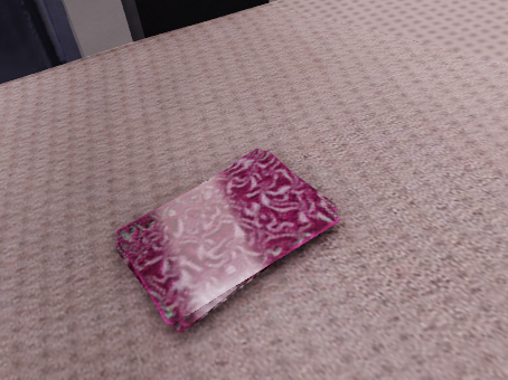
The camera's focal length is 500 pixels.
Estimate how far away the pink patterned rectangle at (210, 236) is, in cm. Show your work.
True span: about 8.6 cm
Edge pixels: (141, 280), (300, 180)
Span in the image = sqrt((300 - 141)^2 + (280 - 180)^2) = 188 px
Depth = focal length * true span / span in the image = 500 * 8.6 / 188 = 22.9 cm
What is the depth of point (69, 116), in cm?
31.6
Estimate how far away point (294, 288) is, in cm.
20.5
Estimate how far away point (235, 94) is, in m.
0.306
